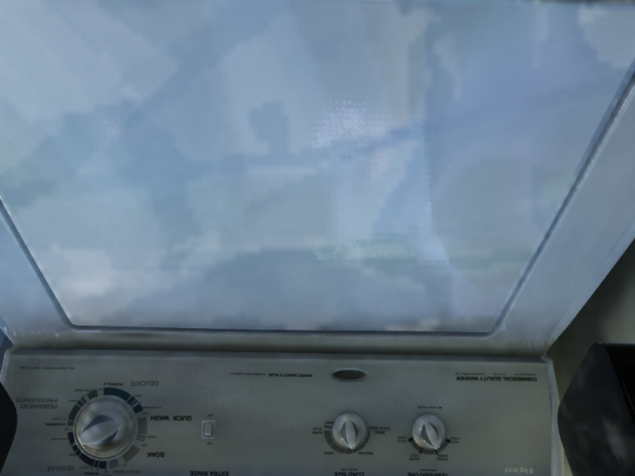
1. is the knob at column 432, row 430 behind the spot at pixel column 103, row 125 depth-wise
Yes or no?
Yes.
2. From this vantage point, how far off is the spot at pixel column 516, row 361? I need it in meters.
0.726m.
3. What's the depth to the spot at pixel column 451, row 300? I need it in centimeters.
64.8cm.
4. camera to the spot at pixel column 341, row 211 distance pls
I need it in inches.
20.6in.
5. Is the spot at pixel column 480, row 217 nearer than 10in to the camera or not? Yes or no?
No.
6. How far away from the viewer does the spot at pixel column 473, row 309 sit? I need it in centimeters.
66.6cm.
